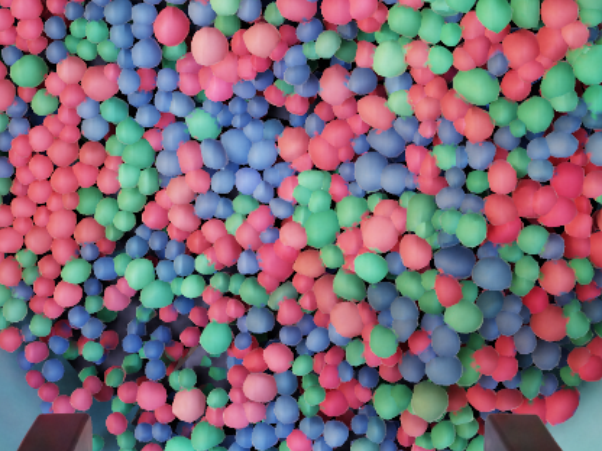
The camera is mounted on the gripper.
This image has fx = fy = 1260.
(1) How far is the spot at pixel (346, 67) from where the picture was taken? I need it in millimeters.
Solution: The spot at pixel (346, 67) sits about 259 millimeters away.
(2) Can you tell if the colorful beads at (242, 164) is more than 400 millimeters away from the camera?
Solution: no
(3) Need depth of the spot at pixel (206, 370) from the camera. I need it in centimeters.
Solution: It's 27.5 centimeters away.
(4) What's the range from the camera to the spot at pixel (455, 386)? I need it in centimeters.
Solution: That's 25.9 centimeters.
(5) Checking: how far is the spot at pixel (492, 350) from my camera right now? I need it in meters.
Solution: Maybe 0.256 meters.
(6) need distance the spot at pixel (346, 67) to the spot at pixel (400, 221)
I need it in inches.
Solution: Looks like 1.3 inches.
